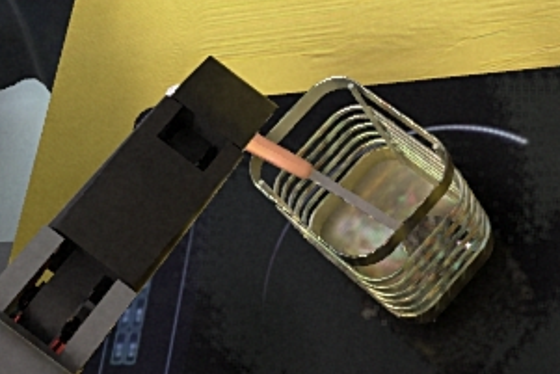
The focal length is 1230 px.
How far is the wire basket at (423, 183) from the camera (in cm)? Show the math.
Actual size: about 13.3 cm
Edge pixels: (286, 114), (472, 277)
Apparent size = sqrt((472 - 286)^2 + (277 - 114)^2) = 247 px
Distance from the camera = focal length * actual size / apparent size = 1230 * 13.3 / 247 = 66.2 cm
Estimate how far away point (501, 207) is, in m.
0.696
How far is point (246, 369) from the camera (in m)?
0.709
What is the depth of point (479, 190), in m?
0.707
